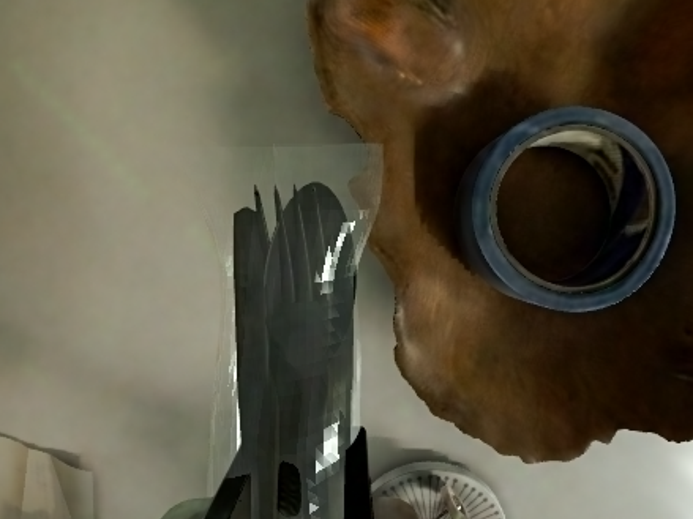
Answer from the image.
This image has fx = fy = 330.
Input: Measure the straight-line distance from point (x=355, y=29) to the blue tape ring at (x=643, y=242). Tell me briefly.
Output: About 0.164 meters.
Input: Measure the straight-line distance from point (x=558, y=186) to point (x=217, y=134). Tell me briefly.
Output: About 0.196 meters.
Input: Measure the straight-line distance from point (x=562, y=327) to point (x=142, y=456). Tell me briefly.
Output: About 0.275 meters.
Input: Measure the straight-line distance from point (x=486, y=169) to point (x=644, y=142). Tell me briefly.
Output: About 0.076 meters.
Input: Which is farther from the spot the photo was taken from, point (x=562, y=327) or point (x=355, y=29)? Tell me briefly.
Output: Farther: point (x=562, y=327)
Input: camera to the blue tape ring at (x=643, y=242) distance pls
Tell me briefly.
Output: Around 0.153 meters.
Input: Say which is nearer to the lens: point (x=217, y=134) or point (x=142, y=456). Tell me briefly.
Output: Should be point (x=217, y=134).
